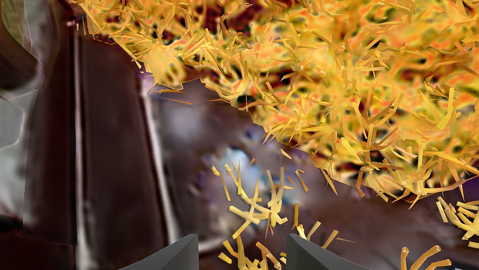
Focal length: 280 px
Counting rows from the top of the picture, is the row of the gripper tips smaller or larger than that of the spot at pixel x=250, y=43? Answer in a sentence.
The row number is larger for the gripper tips.
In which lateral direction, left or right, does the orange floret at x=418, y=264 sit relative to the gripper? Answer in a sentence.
With the gripper as reference, the orange floret at x=418, y=264 sits to the right.
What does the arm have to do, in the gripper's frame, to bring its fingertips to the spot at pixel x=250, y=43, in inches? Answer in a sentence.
In the gripper's own frame, the offset from the fingertips to the spot at pixel x=250, y=43 is 0.2 in to the right, 3.1 in up and 3.8 in forward.
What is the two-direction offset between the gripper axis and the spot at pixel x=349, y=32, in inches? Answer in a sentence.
The sideways and vertical offset from the gripper's axis to the spot at pixel x=349, y=32 is 2.0 in to the right and 3.1 in up.
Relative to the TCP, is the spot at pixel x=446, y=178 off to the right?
yes
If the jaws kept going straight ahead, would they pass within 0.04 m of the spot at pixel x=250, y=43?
no
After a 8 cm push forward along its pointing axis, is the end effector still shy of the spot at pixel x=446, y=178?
no
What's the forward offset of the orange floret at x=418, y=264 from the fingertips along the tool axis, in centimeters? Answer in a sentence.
The forward distance from the fingertips along the tool axis to the orange floret at x=418, y=264 is 1.3 cm.
